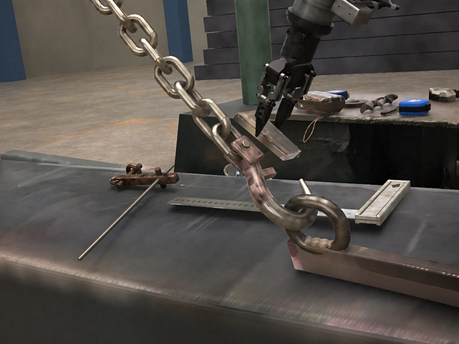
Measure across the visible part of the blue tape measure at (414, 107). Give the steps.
Actual size ~ 7.5 cm
Edge pixels: (396, 107), (430, 107)
Size in pixels = 430 - 396 = 34 px
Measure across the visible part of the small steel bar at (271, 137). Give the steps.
Actual size ~ 11.8 cm
Edge pixels: (241, 112), (296, 157)
Size in pixels = sqrt((296 - 241)**2 + (157 - 112)**2) = 71 px
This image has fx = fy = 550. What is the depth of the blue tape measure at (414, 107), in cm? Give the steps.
Depth = focal length * actual size / size in pixels = 550 * 7.5 / 34 = 121.3 cm
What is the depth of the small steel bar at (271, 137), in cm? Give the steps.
Depth = focal length * actual size / size in pixels = 550 * 11.8 / 71 = 91.4 cm
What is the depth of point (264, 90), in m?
0.827
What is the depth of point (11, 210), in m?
0.746
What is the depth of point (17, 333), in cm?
68.8
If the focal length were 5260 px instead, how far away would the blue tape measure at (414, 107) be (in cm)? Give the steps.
Depth = focal length * actual size / size in pixels = 5260 * 7.5 / 34 = 1160.3 cm
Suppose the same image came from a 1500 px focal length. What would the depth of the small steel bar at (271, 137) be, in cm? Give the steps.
Depth = focal length * actual size / size in pixels = 1500 * 11.8 / 71 = 249.3 cm
